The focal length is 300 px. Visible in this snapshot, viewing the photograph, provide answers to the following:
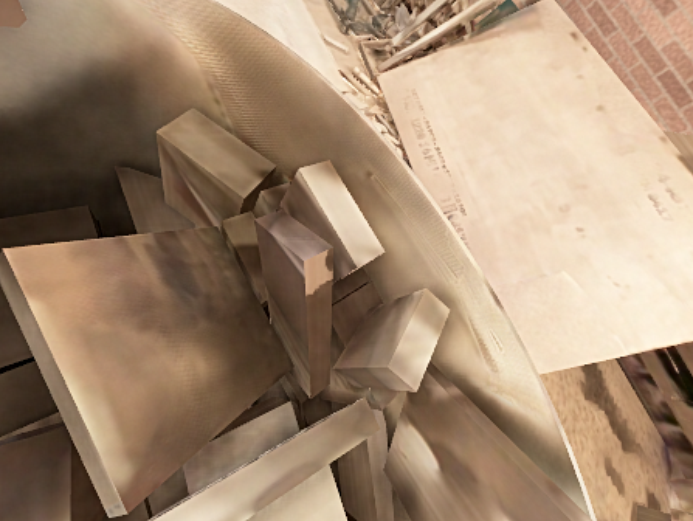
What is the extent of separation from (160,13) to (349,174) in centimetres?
12.1

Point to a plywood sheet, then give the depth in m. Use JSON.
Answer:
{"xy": [565, 230], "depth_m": 1.517}

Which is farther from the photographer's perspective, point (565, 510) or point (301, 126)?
point (301, 126)

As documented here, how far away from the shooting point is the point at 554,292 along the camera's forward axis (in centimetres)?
146.2

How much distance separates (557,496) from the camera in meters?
0.108

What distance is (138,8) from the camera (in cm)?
13.7

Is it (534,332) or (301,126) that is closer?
(301,126)

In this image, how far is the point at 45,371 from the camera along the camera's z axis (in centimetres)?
11.0

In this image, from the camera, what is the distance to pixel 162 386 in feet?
0.414

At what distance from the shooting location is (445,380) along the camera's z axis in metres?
0.156

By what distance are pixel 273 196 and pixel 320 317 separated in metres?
0.079

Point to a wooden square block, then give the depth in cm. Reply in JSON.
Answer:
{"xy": [155, 301], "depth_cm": 14.0}

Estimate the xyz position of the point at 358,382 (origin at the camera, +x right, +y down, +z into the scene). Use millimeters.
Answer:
(6, 61, 154)

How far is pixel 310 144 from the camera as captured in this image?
0.564 feet

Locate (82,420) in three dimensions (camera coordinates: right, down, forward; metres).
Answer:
(-0.092, 0.055, 0.103)

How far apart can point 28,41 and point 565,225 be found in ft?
6.169

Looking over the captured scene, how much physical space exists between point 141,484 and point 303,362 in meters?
0.087

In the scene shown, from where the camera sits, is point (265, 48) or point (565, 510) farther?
point (265, 48)

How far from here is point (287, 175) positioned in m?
0.199
